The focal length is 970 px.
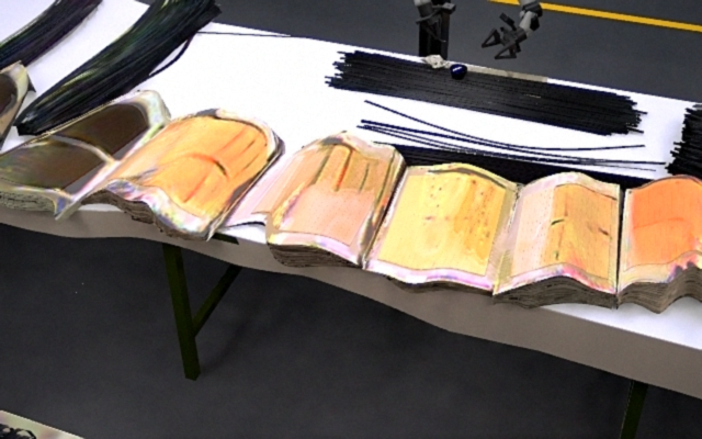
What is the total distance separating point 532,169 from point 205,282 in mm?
1445

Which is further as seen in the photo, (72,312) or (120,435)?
(72,312)

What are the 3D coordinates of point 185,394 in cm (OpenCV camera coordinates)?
(-57.7, 61.2, 340.1)

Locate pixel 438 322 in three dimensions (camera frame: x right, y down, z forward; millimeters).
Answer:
(248, 292, 2772)

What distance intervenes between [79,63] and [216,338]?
115.8 cm

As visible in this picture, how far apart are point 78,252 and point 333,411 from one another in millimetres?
1361

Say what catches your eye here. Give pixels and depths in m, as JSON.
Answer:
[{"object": "black straps", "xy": [155, 34], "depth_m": 3.696}]

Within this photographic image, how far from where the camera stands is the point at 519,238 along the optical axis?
2756 mm

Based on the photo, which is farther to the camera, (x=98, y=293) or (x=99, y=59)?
(x=98, y=293)

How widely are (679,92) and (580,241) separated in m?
2.58

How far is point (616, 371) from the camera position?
2.63m

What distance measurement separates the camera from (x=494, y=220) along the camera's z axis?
9.328 ft

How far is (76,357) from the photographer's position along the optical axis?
354.8cm

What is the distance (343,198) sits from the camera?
2863 millimetres

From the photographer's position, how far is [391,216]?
9.518 feet

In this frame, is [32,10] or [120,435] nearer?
[120,435]

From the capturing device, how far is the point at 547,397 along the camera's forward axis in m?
3.37

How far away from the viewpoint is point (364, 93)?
346.8cm
